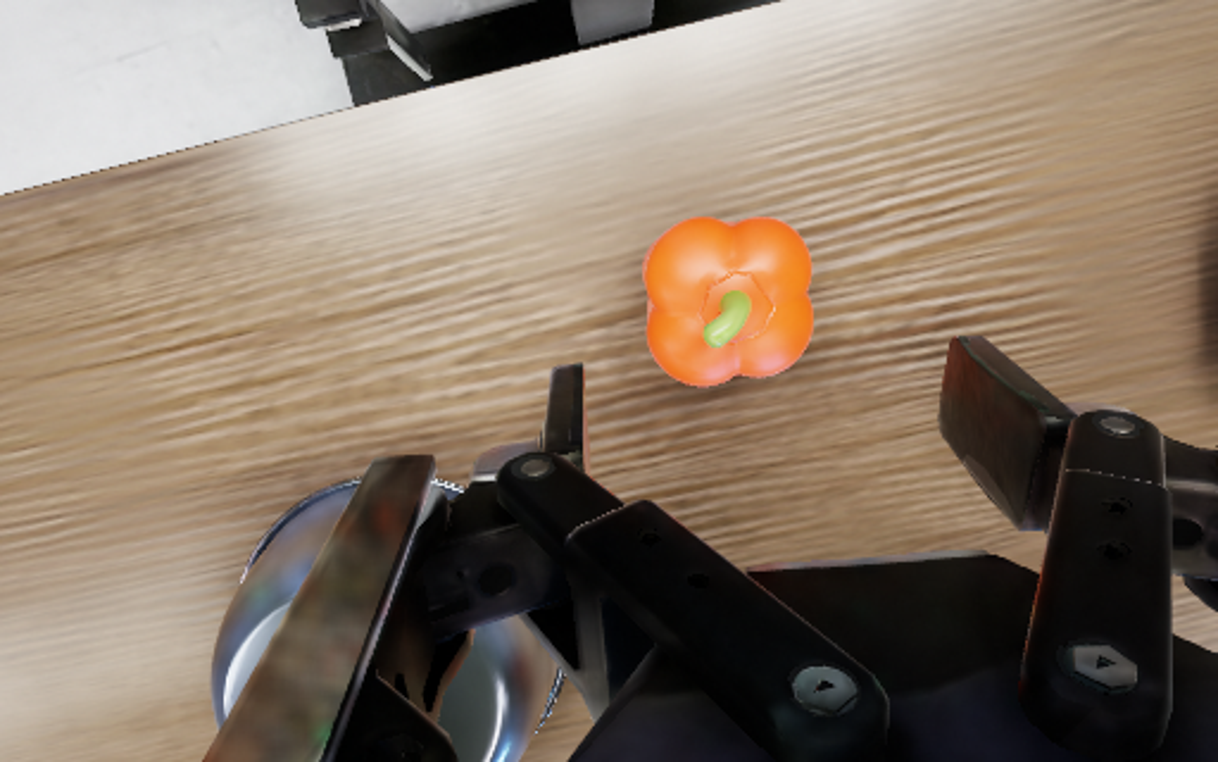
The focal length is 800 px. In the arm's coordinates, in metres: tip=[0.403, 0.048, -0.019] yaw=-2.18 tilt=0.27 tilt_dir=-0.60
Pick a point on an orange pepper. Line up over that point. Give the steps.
Orange pepper: at (693, 277)
Going straight down, the gripper lands at: (730, 349)
Error right in the image ≈ -0.009 m
Error up in the image ≈ 0.020 m
Image right, in the arm's axes = (cos(yaw), sin(yaw)) = (cos(-2.18), sin(-2.18)) = (-0.572, -0.820)
Image up, in the arm's axes = (-sin(yaw), cos(yaw)) = (0.820, -0.572)
Move = error right × image right + error up × image up = -0.009 × (-0.572, -0.820) + 0.020 × (0.820, -0.572) = (0.022, -0.004) m
Target = tip + move = (0.403, 0.048) + (0.022, -0.004) = (0.425, 0.044) m
Distance to move = √(0.022² + (-0.004)²) = 0.022 m
Lined up already (within 0.02 m)? 0.022 ≥ 0.02, so no
